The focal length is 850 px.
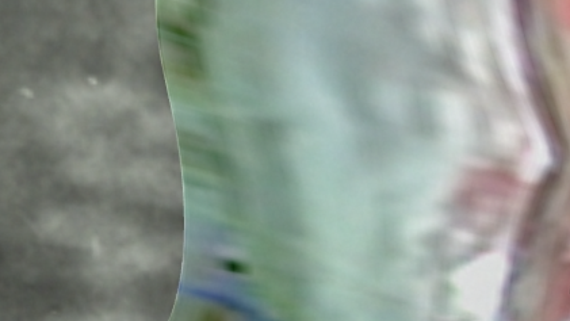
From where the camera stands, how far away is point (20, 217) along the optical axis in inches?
4.75

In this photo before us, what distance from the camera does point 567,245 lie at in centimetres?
12.5

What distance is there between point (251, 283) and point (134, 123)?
0.090 ft

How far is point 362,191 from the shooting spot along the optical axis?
116 mm

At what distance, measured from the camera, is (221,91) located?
0.359 feet

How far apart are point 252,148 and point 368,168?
0.02 meters

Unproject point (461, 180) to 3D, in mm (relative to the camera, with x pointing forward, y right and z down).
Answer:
(118, 24, 3)

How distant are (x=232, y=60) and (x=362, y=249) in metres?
0.03

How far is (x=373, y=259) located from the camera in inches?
4.68

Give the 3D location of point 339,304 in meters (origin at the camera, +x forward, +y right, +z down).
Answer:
(0.120, 0.008, 0.020)

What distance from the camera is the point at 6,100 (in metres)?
0.12

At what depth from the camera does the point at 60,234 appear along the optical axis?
0.398 ft

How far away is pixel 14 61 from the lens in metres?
0.11

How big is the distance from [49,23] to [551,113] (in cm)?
6.8

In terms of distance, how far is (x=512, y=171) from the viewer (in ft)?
0.39

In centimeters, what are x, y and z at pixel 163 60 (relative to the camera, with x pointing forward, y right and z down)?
(10.8, -1.6, -1.3)

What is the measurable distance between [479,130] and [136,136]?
4.6 cm

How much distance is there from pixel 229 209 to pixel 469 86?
0.04m
